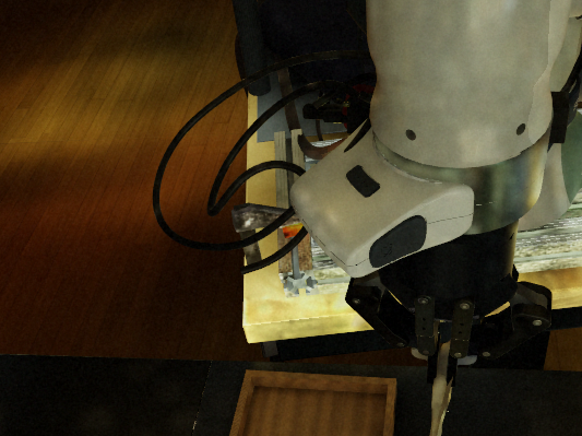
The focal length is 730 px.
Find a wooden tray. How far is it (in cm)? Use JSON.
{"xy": [357, 383], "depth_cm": 75.1}
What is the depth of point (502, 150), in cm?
32.7
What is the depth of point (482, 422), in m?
0.730
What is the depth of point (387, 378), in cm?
75.0
